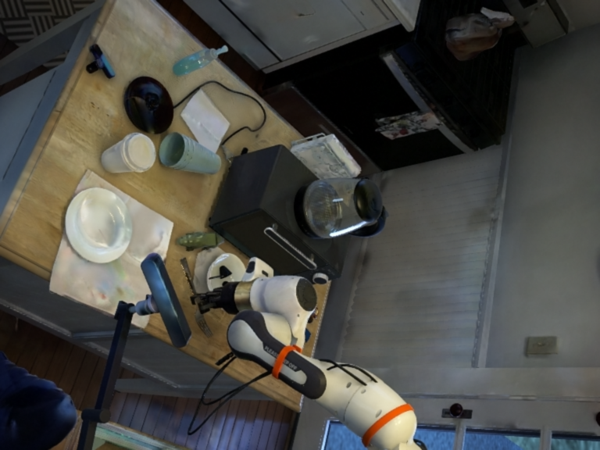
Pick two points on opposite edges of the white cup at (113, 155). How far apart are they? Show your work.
Real size ≈ 6.1 cm
Edge pixels: (110, 147), (119, 172)
Apparent size = √((119 - 110)² + (172 - 147)²) = 27 px
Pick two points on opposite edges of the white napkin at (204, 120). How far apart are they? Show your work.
Real size ≈ 14.2 cm
Edge pixels: (189, 101), (220, 141)
Apparent size = √((220 - 189)² + (141 - 101)²) = 51 px
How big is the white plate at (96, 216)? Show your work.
Real size ≈ 17.1 cm
Edge pixels: (72, 199), (124, 251)
Apparent size = √((124 - 72)² + (251 - 199)²) = 74 px
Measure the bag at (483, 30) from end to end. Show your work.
Real size ≈ 29.1 cm
Edge pixels: (446, 43), (517, 19)
Apparent size = √((517 - 446)² + (43 - 19)²) = 75 px
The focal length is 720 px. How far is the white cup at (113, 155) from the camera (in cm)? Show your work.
Distance = focal length × real size / apparent size = 720 × 6.1 / 27 = 162.7 cm
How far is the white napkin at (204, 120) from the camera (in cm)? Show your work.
Distance = focal length × real size / apparent size = 720 × 14.2 / 51 = 200.5 cm
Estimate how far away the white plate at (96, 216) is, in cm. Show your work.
Distance = focal length × real size / apparent size = 720 × 17.1 / 74 = 166.4 cm
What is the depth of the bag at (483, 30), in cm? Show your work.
Distance = focal length × real size / apparent size = 720 × 29.1 / 75 = 279.4 cm
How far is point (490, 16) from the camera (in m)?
2.910
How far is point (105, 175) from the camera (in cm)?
169.8
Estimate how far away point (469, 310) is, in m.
3.102
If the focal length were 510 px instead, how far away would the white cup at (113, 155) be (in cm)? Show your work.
Distance = focal length × real size / apparent size = 510 × 6.1 / 27 = 115.2 cm
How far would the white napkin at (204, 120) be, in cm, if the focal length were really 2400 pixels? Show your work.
Distance = focal length × real size / apparent size = 2400 × 14.2 / 51 = 668.2 cm
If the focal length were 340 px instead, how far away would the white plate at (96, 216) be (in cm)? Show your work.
Distance = focal length × real size / apparent size = 340 × 17.1 / 74 = 78.6 cm
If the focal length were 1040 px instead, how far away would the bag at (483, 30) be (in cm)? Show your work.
Distance = focal length × real size / apparent size = 1040 × 29.1 / 75 = 403.5 cm
